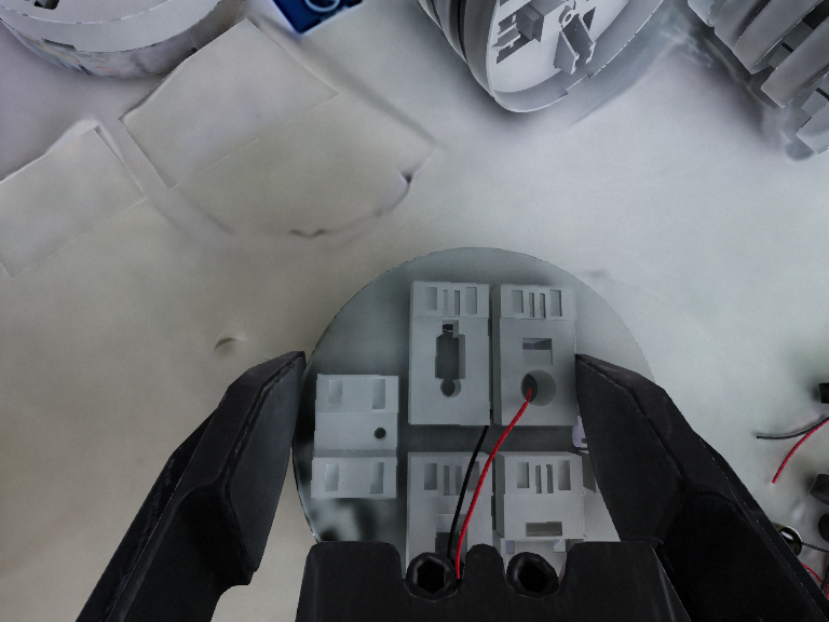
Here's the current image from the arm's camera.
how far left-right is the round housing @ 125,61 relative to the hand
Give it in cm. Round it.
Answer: 12 centimetres left
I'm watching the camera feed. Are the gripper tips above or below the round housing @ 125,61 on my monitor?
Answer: below
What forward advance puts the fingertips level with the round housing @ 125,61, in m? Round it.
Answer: 0.10 metres
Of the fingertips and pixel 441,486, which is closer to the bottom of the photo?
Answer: pixel 441,486
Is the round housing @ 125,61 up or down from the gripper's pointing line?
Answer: up
